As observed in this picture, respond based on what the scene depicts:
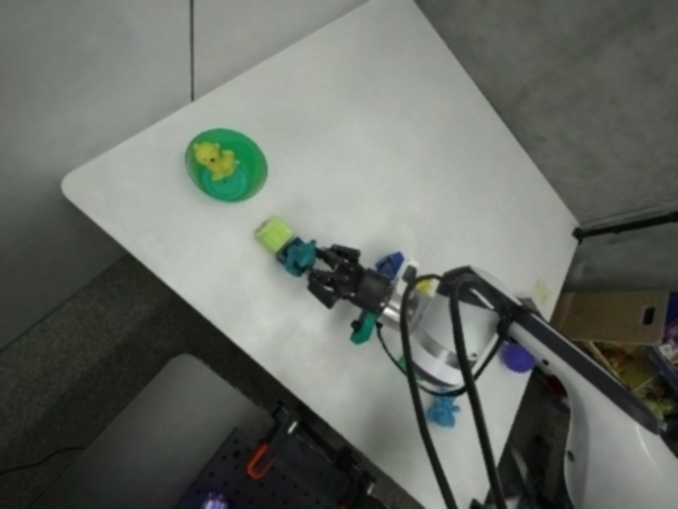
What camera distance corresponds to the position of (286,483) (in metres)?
0.487

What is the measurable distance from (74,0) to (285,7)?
44.2 centimetres

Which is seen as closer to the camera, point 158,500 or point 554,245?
point 158,500

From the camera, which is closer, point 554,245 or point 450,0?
point 450,0

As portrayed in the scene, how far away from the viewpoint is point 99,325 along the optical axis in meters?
1.014

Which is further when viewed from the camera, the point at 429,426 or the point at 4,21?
the point at 429,426

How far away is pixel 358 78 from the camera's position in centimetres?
88.0

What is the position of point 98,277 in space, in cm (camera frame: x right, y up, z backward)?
(-83.4, -8.0, -103.5)

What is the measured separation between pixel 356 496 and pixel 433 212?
71.9 cm

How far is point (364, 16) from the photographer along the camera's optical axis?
94.1 centimetres

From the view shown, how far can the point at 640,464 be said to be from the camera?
0.888 feet

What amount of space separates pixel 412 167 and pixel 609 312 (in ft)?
3.722

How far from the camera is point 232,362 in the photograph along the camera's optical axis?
1167 millimetres

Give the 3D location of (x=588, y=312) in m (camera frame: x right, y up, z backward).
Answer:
(1.131, -0.261, -1.352)

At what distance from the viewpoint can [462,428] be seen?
2.638 ft

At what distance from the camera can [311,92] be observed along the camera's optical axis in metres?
0.800

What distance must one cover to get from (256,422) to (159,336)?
2.553ft
